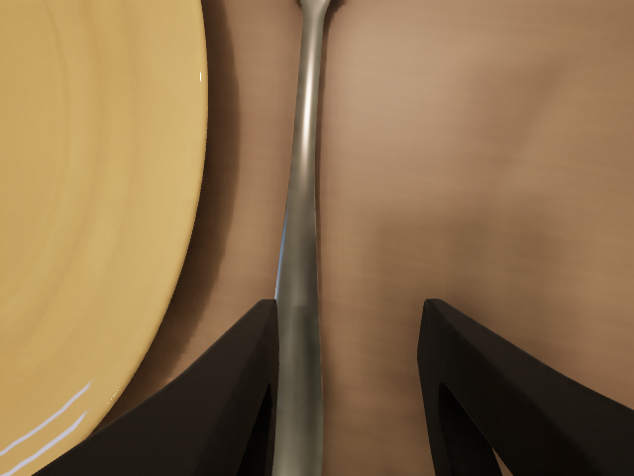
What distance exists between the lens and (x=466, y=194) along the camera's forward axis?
107 millimetres

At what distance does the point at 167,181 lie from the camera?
0.096 m

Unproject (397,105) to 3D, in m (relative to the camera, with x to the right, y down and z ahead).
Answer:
(0.019, -0.031, 0.107)

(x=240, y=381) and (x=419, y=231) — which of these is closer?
(x=240, y=381)

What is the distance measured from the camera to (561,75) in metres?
0.101

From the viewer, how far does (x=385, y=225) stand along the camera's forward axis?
0.110 metres

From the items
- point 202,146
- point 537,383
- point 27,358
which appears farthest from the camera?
point 27,358

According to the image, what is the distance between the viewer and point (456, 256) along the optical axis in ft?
0.355

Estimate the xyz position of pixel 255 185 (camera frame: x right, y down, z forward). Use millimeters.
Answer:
(-15, -13, 114)

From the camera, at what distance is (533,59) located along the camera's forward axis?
4.01 inches

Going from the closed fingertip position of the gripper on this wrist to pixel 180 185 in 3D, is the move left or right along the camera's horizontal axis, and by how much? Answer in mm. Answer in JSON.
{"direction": "left", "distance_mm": 34}

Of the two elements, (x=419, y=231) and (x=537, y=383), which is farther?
(x=419, y=231)

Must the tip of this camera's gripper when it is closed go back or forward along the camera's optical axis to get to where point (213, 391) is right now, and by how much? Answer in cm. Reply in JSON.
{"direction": "back", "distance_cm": 3.9}

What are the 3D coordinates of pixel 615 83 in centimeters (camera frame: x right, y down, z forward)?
(6.5, -3.4, 10.0)

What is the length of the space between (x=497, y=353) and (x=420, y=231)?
5.5 cm

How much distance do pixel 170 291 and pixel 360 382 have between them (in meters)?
0.051

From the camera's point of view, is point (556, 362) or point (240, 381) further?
point (556, 362)

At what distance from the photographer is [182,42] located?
9.2 centimetres

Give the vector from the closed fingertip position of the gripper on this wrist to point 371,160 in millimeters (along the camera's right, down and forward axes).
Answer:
(7, -35, 24)

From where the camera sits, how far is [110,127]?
109 millimetres

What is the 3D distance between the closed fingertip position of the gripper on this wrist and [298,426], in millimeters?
44

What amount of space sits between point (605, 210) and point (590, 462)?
3.29 inches

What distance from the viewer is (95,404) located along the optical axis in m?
0.102

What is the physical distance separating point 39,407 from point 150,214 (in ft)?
0.178

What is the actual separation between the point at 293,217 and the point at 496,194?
0.154 ft

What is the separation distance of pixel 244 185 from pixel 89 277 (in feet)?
0.139

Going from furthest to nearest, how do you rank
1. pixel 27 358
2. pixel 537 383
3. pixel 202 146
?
pixel 27 358
pixel 202 146
pixel 537 383
